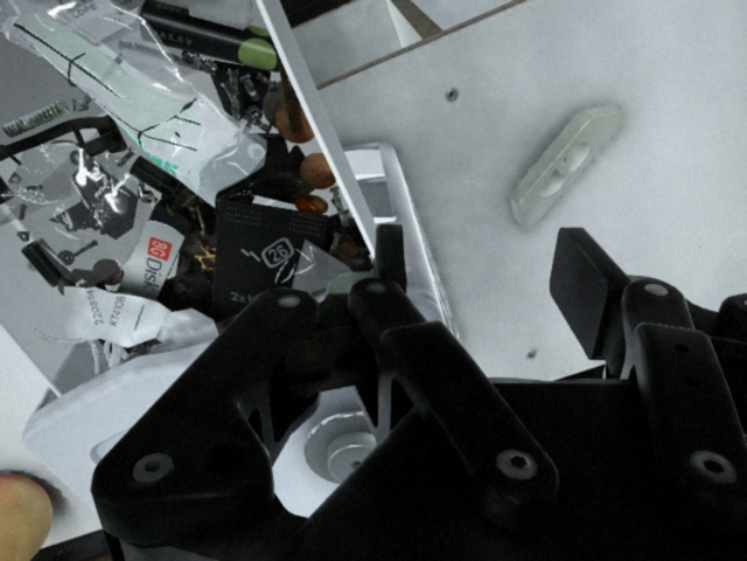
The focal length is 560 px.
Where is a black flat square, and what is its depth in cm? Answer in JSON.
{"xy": [262, 240], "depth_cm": 23.8}
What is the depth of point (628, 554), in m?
0.067
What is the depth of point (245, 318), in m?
0.109
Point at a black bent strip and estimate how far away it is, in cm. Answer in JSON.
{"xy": [26, 143], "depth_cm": 22.0}
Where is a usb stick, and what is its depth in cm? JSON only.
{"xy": [155, 265], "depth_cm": 24.4}
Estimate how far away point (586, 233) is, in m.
0.156
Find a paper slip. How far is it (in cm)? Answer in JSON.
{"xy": [125, 330], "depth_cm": 23.7}
